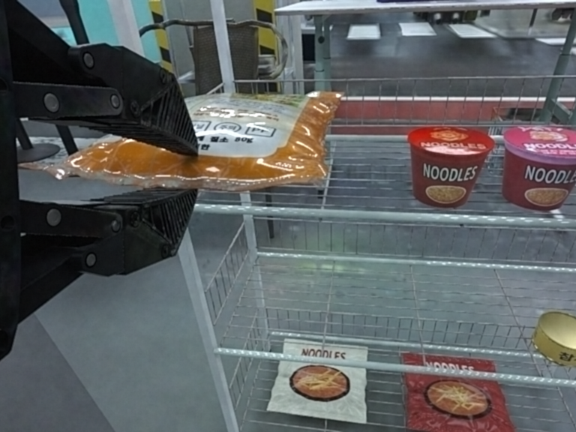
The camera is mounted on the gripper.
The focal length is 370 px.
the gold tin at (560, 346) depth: 0.51m
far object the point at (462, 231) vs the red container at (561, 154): the point at (462, 231)
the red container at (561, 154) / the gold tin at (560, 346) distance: 0.32m
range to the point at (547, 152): 0.36m
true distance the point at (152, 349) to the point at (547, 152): 1.00m
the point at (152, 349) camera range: 1.01m
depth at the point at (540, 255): 1.22m
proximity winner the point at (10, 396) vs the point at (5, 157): the point at (5, 157)
